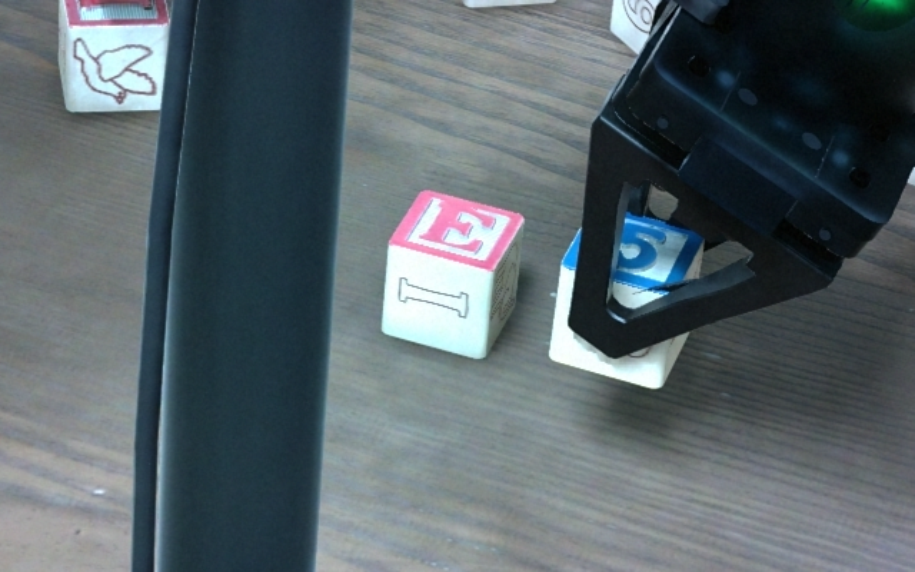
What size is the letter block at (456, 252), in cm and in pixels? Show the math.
True span ~ 4.1 cm
Opposite edges: (432, 347), (470, 201)
Span in pixels = sqrt((470 - 432)**2 + (347 - 201)**2) = 151 px
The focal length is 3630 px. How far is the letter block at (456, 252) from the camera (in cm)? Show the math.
Distance from the camera = focal length * true span / span in pixels = 3630 * 4.1 / 151 = 98.6 cm
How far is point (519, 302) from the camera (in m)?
1.005
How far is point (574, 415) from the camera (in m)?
0.966
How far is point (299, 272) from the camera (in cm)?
52.5
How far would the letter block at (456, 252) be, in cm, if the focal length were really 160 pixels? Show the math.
Distance from the camera = focal length * true span / span in pixels = 160 * 4.1 / 151 = 4.3 cm
